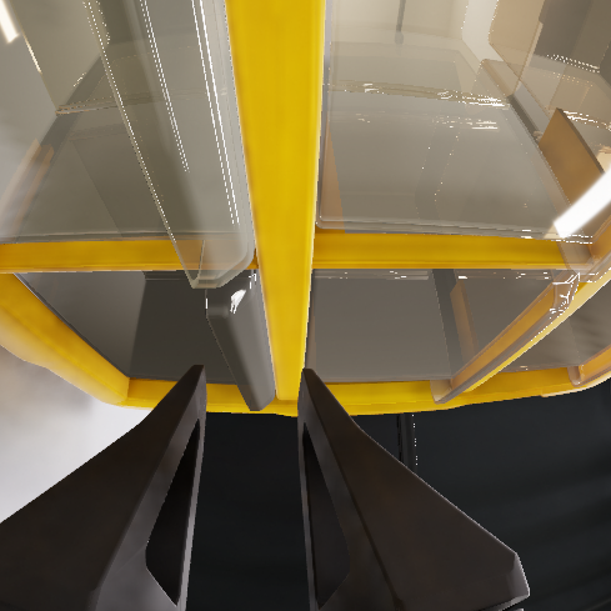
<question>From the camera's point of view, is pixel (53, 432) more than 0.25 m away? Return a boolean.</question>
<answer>false</answer>
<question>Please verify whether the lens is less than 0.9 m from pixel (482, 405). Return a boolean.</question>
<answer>false</answer>
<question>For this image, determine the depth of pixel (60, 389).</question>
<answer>0.165 m</answer>
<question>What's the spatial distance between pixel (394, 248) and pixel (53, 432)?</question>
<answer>0.174 m</answer>
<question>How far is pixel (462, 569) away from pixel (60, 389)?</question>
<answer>0.190 m</answer>
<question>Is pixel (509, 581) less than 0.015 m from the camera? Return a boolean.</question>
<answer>false</answer>
